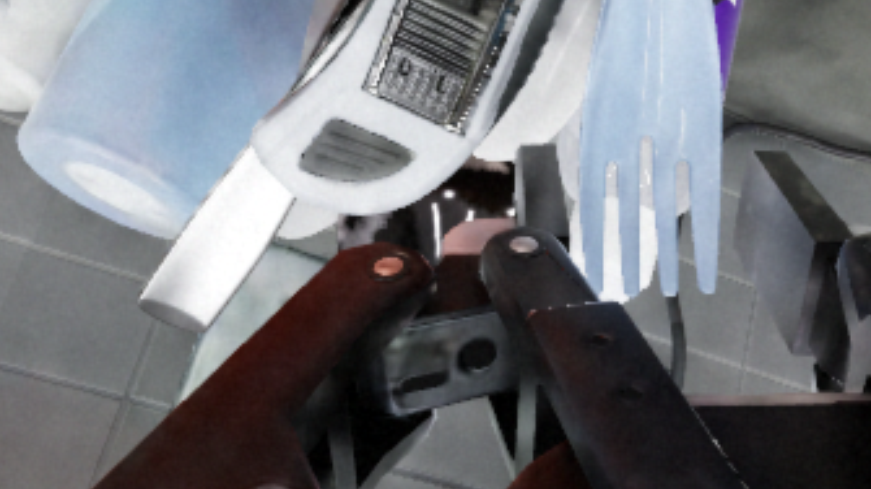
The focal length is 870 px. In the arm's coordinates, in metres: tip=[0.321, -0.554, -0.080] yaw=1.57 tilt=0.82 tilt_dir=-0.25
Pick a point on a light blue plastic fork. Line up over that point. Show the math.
Light blue plastic fork: pixel (646, 92)
Spot straight below the gripper: (652, 159)
Offset right in the image ≈ -0.005 m
Offset up in the image ≈ 0.007 m
Image right, in the arm's axes = (cos(yaw), sin(yaw)) = (cos(1.57), sin(1.57)) = (0.001, 1.000)
Image up, in the arm's axes = (-sin(yaw), cos(yaw)) = (-1.000, 0.001)
Move = offset right × image right + offset up × image up = -0.005 × (0.001, 1.000) + 0.007 × (-1.000, 0.001) = (-0.007, -0.005) m
Goal = tip + move = (0.321, -0.554) + (-0.007, -0.005) = (0.314, -0.559) m
Length of the move = √((-0.007)² + (-0.005)²) = 0.009 m
Lined up to begin with (within 0.02 m)? 0.009 < 0.02, so yes
